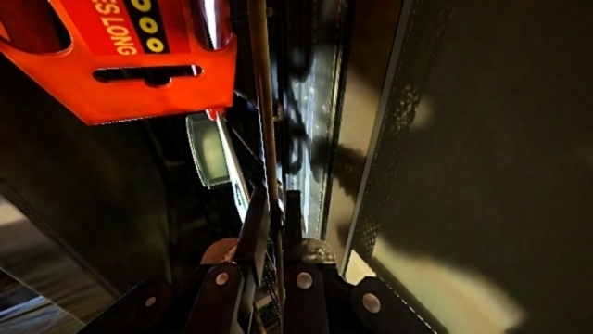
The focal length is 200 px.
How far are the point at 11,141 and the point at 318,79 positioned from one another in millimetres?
162

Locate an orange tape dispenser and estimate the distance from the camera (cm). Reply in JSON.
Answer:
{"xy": [158, 43], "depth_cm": 6.1}

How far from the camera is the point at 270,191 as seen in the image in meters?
0.079

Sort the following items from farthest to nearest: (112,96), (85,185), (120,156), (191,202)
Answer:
1. (191,202)
2. (120,156)
3. (85,185)
4. (112,96)

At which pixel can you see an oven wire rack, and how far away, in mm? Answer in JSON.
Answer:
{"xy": [259, 47], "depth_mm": 52}

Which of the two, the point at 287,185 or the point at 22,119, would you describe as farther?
the point at 287,185

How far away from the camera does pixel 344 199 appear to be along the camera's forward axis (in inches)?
6.45

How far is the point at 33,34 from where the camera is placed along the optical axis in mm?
60

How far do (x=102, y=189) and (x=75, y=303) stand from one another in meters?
0.070

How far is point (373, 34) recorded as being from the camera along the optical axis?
0.101 metres

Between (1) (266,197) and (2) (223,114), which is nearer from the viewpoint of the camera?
(1) (266,197)

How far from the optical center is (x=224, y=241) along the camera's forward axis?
0.246 feet

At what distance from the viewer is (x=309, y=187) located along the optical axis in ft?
0.711

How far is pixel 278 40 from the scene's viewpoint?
0.165 metres

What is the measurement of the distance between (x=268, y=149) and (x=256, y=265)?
4.2 cm

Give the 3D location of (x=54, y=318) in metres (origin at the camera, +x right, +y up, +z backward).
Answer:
(-0.737, -0.461, -0.601)

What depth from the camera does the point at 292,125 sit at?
22.1cm

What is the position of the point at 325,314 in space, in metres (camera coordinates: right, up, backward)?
(0.008, -0.038, -0.052)

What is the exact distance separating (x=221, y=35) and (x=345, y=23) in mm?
75
